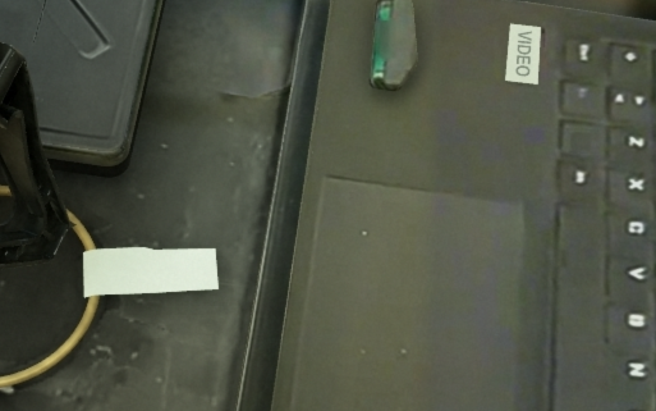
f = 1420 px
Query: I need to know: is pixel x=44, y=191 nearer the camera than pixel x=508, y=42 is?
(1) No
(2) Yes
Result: (2)
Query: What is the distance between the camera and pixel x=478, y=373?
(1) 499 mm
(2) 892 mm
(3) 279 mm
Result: (1)
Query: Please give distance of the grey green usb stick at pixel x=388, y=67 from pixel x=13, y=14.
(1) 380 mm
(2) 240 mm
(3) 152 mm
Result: (3)
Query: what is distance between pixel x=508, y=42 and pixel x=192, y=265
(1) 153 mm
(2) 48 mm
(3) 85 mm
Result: (1)
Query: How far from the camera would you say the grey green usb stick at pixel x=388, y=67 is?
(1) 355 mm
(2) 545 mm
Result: (2)
